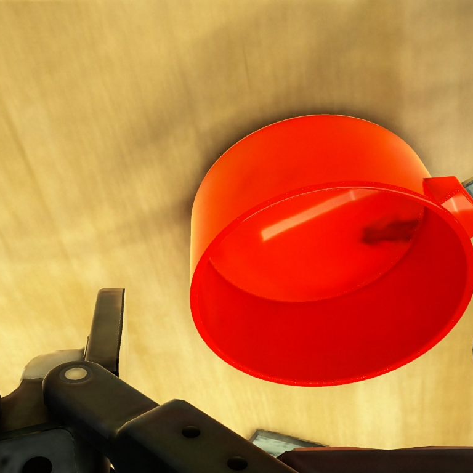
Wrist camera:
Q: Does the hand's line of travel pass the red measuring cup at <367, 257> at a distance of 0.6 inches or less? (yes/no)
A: no
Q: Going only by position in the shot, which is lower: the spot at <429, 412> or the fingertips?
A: the spot at <429, 412>
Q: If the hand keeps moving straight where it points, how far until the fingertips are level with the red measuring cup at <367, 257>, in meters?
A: about 0.030 meters
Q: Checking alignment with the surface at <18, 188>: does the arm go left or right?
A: left
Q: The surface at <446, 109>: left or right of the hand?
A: right
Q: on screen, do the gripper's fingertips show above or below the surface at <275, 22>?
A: below
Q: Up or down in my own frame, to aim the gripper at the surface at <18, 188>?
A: up
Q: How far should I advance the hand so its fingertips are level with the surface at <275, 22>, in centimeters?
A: about 0.9 centimeters
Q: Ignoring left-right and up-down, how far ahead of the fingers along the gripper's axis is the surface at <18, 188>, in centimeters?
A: about 2.7 centimeters
